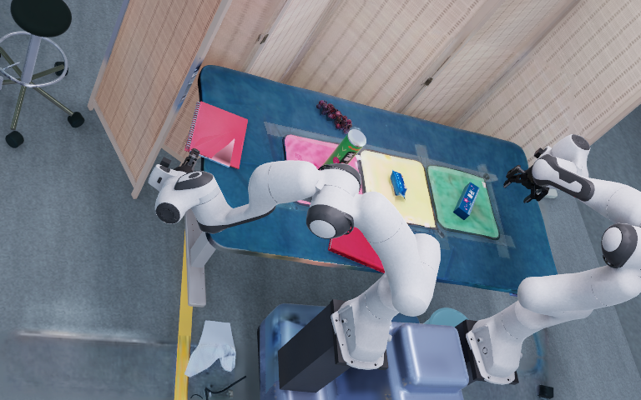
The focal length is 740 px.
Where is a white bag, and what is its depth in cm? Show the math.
Position in the image: (219, 345)
Edges: (209, 321), (209, 366)
Apparent size = 366 - 321 = 45 px
Physical size ~ 17.9 cm
Depth = focal length * physical size / apparent size = 740 * 17.9 / 45 = 294.4 cm
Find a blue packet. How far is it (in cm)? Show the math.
Position in the image: (401, 191)
Edges: (394, 170), (402, 197)
Apparent size = sqrt((402 - 394)**2 + (197 - 170)**2) = 28 px
Physical size ~ 9.9 cm
Depth = focal length * physical size / apparent size = 740 * 9.9 / 28 = 261.6 cm
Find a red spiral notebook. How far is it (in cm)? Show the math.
Position in the image: (222, 140)
Edges: (190, 128), (243, 141)
Apparent size = sqrt((243 - 190)**2 + (141 - 128)**2) = 55 px
Physical size ~ 18.5 cm
Depth = focal length * physical size / apparent size = 740 * 18.5 / 55 = 248.9 cm
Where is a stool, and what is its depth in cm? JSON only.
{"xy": [47, 25], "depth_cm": 262.8}
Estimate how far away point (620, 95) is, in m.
2.75
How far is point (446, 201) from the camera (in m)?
2.76
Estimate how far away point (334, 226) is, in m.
1.82
